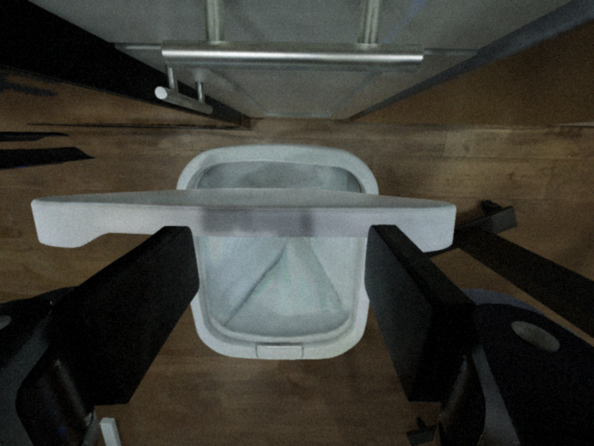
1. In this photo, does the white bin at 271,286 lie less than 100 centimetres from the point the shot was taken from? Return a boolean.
true
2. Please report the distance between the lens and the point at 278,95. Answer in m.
Around 0.436 metres.
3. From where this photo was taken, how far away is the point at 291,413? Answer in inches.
That's 52.2 inches.
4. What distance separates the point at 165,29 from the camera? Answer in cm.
Around 16.7 centimetres.
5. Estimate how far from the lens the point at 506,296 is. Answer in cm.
The depth is 4.4 centimetres.
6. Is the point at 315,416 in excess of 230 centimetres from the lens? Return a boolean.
false
